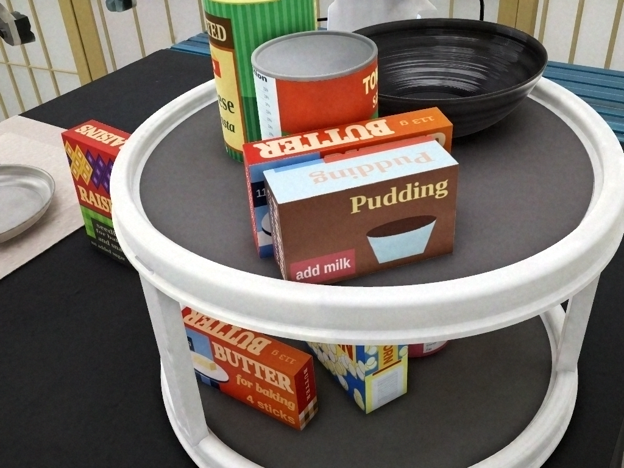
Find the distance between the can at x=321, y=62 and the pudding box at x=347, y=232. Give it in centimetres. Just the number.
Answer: 9.0
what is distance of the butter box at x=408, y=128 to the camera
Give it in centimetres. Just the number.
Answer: 30.7
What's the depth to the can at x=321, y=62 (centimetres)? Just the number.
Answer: 31.8
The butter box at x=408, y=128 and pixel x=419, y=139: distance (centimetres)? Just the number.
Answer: 0.8
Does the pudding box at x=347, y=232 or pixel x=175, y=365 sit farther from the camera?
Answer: pixel x=175, y=365
